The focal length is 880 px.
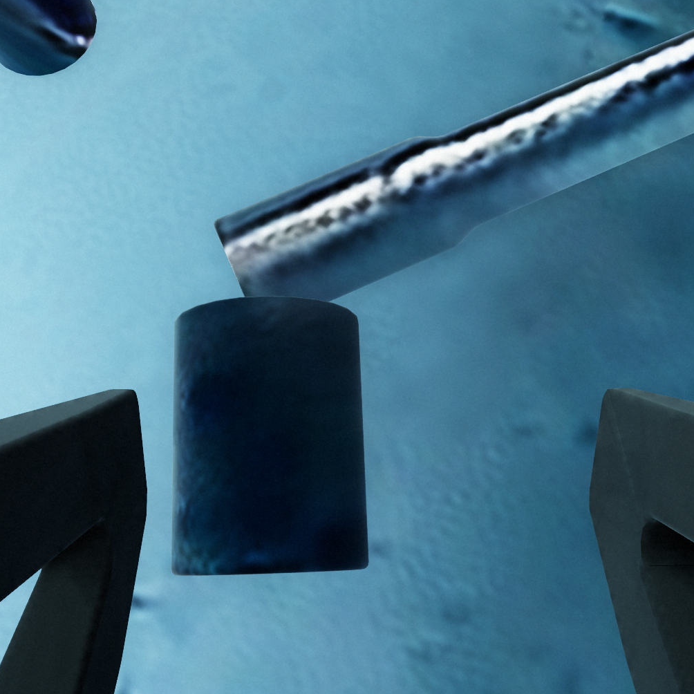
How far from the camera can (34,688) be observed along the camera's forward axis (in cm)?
7.0

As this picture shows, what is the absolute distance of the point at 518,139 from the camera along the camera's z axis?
11.7cm

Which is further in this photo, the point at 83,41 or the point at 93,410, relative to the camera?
the point at 83,41

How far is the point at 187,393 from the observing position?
4.09 inches

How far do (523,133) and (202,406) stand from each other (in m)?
0.06

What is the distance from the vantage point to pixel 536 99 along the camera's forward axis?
4.72 inches

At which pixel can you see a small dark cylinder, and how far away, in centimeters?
(258,396), 10.0 centimeters

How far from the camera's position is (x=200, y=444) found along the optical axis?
0.10m

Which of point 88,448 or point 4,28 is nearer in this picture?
point 88,448

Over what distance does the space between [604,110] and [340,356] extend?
0.05m

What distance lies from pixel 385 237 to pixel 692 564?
0.06 m

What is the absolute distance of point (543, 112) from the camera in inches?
4.63

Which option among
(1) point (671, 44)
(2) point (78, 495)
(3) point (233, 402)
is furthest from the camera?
(1) point (671, 44)

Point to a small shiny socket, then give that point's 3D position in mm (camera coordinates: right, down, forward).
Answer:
(34, 31), at (-46, -46, 126)

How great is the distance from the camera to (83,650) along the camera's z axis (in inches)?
2.83

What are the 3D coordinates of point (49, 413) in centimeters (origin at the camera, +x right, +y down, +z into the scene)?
(-2.3, 0.5, 6.9)

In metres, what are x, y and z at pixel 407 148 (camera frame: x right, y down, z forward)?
(0.008, -0.027, 0.117)

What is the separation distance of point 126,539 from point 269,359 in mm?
27

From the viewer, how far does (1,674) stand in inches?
2.77
